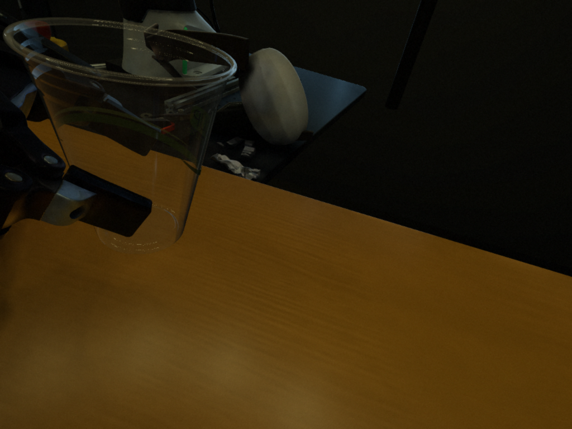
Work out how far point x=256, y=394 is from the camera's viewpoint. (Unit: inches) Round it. 8 inches.
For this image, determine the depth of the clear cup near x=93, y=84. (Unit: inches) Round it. 5 inches.
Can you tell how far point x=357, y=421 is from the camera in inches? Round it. 8 inches.
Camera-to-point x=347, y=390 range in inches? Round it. 8 inches.
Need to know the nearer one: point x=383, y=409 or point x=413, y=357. Point x=383, y=409.
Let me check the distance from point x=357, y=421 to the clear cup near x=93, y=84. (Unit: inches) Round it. 9 inches.
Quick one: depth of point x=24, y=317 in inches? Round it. 9 inches.
